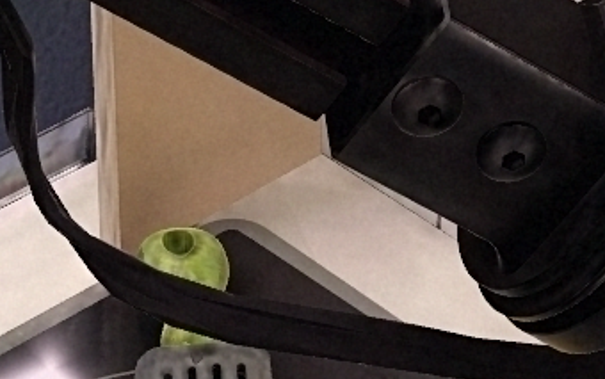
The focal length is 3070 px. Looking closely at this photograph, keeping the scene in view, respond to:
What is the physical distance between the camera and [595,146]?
1.235 feet

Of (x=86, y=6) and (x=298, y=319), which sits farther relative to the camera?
(x=86, y=6)

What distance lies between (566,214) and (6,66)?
72mm

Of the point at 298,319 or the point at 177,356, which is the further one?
the point at 177,356

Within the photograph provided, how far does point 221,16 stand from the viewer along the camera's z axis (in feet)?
1.196

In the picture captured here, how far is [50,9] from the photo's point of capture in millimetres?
1089

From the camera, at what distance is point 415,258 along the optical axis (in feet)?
2.711

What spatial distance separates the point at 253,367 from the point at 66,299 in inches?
2.80

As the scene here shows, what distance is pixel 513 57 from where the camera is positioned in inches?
14.51

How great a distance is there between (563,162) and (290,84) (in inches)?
1.40

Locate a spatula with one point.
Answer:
[203, 351]

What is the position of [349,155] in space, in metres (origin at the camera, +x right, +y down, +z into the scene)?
(0.006, -0.004, 0.375)

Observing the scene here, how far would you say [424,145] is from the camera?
0.375m

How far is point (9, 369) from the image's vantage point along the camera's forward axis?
0.782 m

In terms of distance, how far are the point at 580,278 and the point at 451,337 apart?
75 millimetres

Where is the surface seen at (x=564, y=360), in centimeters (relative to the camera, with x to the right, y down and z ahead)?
(3.8, 2.5, 44.9)

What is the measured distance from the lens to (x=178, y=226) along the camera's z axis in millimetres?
833

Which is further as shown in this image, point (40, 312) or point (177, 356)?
point (40, 312)
